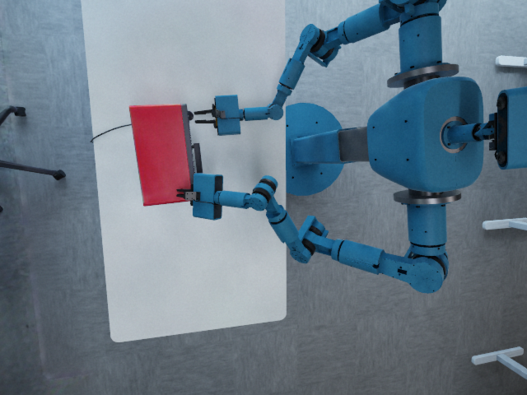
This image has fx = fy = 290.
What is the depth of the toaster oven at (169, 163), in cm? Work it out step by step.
Actual size ≈ 33.0 cm
Edge pixels: (161, 104), (175, 203)
Size in pixels = √((175 - 161)² + (203 - 104)²) = 100 px
Depth = focal length × actual size / size in pixels = 290 × 33.0 / 100 = 95.7 cm
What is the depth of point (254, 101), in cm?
121.2
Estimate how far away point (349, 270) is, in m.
2.248
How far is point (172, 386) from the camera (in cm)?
204.0
